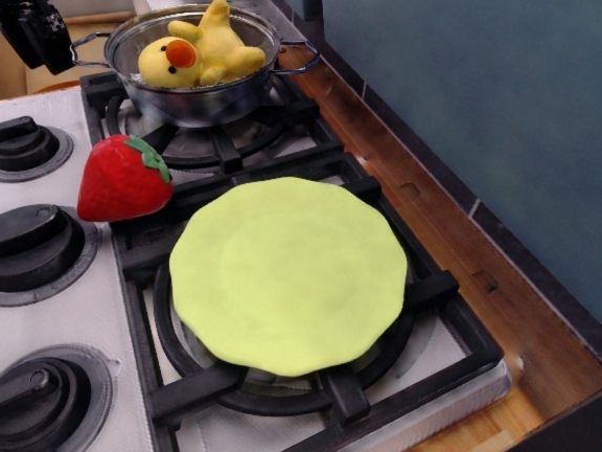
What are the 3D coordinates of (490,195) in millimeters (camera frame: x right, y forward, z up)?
(82, 176, 13)

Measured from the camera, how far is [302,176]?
232 millimetres

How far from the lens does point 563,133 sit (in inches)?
5.17

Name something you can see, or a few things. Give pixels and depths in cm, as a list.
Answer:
- yellow green plate (295,273): 16.9 cm
- stove knob (5,150): 23.0 cm
- silver metal pot (261,31): 26.0 cm
- red strawberry (141,187): 18.1 cm

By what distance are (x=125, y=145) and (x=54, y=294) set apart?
74 mm

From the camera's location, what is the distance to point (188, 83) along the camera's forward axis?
0.23m

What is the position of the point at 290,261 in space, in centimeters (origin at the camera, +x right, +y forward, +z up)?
(-0.5, 17.2, -1.5)

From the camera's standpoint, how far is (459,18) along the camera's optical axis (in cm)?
15.5

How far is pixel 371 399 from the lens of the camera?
0.532ft

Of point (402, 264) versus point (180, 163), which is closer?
point (402, 264)

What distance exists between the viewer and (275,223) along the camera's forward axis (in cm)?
18.7

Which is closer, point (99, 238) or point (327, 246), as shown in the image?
point (327, 246)

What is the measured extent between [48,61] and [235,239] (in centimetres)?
29.0

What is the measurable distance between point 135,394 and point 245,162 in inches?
5.45

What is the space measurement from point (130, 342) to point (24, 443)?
0.154 feet

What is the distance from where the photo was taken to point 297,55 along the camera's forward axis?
354 mm

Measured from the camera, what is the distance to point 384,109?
28.8 centimetres

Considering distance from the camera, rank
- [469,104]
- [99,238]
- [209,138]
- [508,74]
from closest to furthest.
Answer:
[508,74] → [469,104] → [99,238] → [209,138]
